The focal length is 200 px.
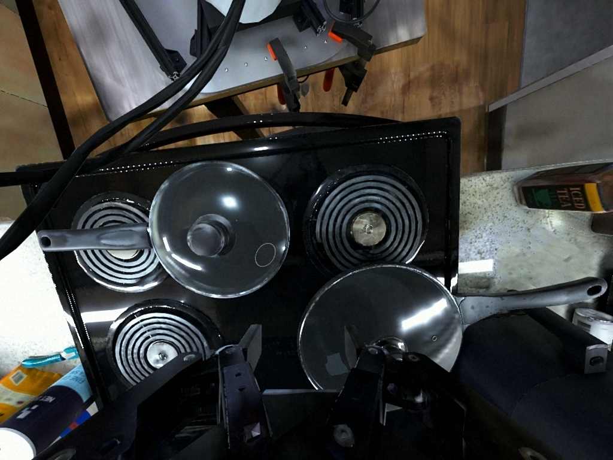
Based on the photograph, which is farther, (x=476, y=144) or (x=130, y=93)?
(x=476, y=144)

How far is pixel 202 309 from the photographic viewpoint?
1.262 feet

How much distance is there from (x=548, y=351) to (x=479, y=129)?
1354 mm

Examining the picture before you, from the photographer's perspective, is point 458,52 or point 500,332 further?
point 458,52

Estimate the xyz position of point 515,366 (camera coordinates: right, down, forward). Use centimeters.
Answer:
(35.7, 23.3, 33.5)

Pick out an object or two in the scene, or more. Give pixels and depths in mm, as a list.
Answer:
- frying pan (525,299): 296 mm
- dark grey saucepan (123,237): 275 mm
- cookware (231,205): 250 mm
- black oven door handle (172,138): 390 mm
- tea bottle (571,185): 312 mm

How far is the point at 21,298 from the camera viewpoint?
1.396 ft

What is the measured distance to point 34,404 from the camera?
357 mm

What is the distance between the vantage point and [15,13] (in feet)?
3.11

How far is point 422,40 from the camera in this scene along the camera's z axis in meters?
1.11

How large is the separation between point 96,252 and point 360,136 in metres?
0.51

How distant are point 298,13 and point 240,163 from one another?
30.8 cm

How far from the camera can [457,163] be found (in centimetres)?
33.5

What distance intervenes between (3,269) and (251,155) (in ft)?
1.94

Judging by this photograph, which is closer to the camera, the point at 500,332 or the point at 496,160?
the point at 500,332

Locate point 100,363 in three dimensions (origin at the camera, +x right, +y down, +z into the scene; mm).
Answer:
(-422, 274, 401)

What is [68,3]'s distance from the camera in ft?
1.22

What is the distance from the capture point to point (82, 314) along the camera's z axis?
15.03 inches
